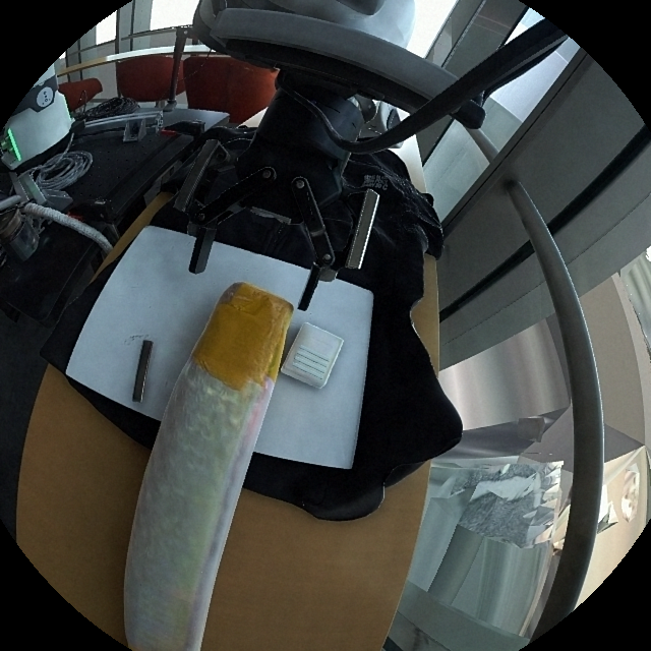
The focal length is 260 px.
Prompt: dist the grey cable coil near <78, 163> to the small dark bar near <140, 377>? (Unit: inches)
Response: Straight line: 16.7 inches.

Prompt: I'd like the distance from the camera to the small dark bar near <140, 377>. (Unit: inches)
Response: Depth: 7.4 inches.

Prompt: Depth of the yellow-ended long tube near <203, 504> from the viewer? (Unit: inches)
Response: I'd estimate 4.9 inches.

